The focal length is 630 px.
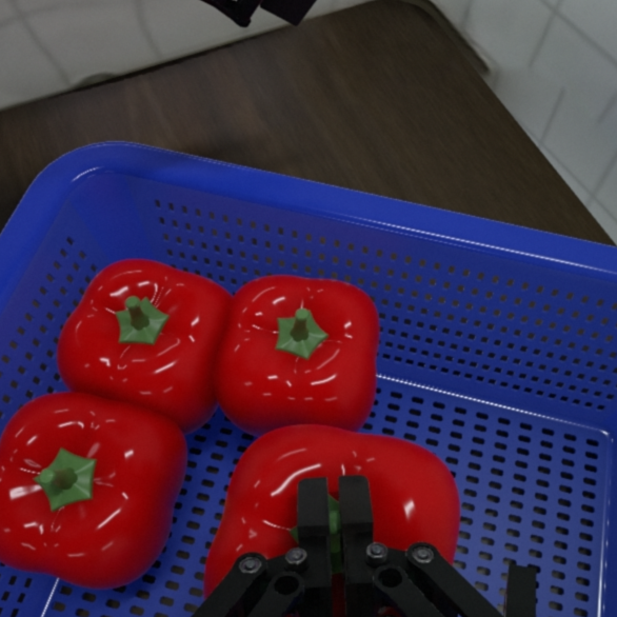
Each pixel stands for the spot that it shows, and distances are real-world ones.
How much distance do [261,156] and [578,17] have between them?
0.227 metres

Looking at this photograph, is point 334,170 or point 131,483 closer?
point 131,483

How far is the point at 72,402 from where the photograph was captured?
0.258 meters

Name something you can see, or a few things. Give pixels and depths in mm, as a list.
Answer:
- red pepper [274, 335]: 275 mm
- blue plastic basket [95, 200]: 310 mm

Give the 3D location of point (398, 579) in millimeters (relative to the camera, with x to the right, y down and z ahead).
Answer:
(20, 61, 139)

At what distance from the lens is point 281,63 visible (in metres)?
0.491

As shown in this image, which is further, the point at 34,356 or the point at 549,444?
the point at 549,444

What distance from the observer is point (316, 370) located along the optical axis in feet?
0.863

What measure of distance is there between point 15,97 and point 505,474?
1.369 ft

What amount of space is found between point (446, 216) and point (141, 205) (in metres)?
0.148

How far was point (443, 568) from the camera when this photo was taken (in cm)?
13.4

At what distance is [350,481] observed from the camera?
162 millimetres

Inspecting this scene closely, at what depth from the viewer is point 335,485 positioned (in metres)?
0.180

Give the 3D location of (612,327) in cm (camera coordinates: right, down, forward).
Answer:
(14.3, 0.9, 28.8)

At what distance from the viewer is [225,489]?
33.8 centimetres

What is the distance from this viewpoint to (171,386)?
26.6cm

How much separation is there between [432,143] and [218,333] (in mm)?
249

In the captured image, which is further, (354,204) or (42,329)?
(42,329)
